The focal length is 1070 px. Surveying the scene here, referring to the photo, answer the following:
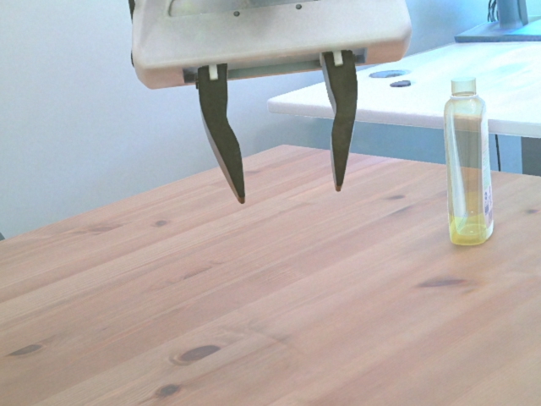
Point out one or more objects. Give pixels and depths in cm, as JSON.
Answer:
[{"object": "clear bottle", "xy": [463, 150], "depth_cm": 92.6}]

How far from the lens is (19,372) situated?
0.790m

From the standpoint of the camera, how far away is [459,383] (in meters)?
0.698

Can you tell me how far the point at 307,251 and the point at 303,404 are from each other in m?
0.301

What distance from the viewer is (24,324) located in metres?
0.882

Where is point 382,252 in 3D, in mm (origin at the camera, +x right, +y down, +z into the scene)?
(101, 44, 956)

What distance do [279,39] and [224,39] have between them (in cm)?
3.9

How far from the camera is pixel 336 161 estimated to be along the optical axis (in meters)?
0.725

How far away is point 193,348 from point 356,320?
0.413 ft

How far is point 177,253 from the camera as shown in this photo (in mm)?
1016

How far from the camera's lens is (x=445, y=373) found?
0.714m

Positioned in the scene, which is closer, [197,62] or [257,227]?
[197,62]

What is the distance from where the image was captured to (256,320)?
836 millimetres

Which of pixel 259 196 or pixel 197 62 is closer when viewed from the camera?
pixel 197 62

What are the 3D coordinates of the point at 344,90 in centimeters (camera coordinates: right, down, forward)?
(5.2, -7.8, 74.5)

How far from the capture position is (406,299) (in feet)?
2.775

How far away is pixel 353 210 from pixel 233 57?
371 millimetres

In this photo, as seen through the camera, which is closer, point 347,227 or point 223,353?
point 223,353
